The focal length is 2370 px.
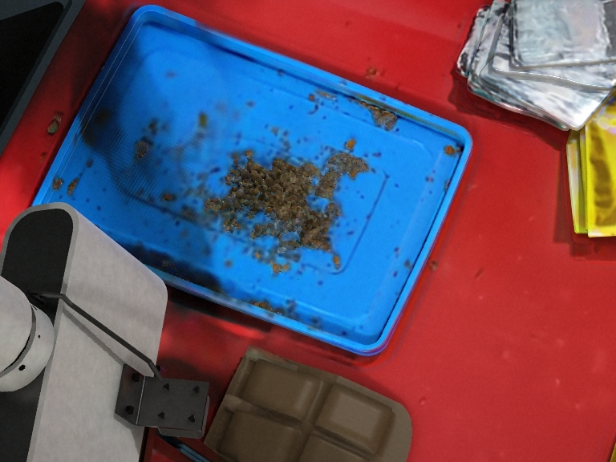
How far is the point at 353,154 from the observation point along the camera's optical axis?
4.694 ft

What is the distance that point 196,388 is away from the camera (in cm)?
122.6

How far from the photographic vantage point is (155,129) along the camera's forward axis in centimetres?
143.7

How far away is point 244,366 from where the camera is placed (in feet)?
4.485

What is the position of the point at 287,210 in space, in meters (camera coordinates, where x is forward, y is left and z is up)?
(1.411, 0.012, 0.012)

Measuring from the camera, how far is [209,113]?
1.442m

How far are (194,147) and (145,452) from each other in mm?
254

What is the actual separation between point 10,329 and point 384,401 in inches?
11.50

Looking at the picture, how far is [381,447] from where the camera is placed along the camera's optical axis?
135.0cm

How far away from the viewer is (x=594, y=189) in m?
1.407

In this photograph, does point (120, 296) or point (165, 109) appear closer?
point (120, 296)

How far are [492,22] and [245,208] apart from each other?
7.66 inches

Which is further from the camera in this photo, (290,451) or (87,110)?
(87,110)

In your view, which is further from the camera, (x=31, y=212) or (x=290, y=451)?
(x=290, y=451)

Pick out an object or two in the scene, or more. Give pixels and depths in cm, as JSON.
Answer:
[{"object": "chocolate crumbs", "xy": [293, 192], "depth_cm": 141.6}, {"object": "blue tray", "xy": [181, 70], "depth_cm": 145.4}, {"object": "foil wrapped bar", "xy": [573, 110], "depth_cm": 142.6}]

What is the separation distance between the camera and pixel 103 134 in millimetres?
1436

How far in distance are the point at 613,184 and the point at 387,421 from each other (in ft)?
0.655

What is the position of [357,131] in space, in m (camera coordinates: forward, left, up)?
(1.437, -0.030, 0.060)
